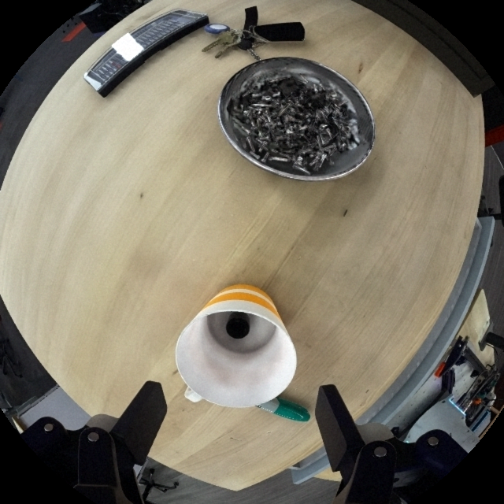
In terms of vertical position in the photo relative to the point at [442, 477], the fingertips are further up.
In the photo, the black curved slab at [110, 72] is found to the left of the gripper.
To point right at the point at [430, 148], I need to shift 25.1 cm to the right and 20.8 cm up.
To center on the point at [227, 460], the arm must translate left.
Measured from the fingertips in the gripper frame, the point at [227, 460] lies 3.3 cm to the left, 26.2 cm down and 10.7 cm forward.
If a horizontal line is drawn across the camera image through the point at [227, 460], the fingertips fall above it.
